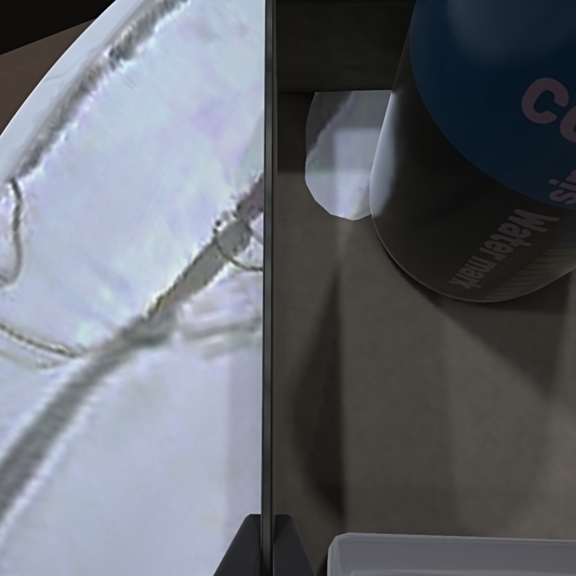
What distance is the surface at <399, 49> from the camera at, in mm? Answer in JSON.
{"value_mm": 174}
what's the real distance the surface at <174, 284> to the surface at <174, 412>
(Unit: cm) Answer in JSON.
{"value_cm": 3.8}
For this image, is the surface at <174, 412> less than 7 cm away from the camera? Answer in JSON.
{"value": false}
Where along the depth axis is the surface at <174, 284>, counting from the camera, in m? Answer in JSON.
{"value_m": 0.181}
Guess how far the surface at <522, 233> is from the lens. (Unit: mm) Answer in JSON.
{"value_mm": 119}
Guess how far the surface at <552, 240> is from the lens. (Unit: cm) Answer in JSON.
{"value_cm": 11.9}
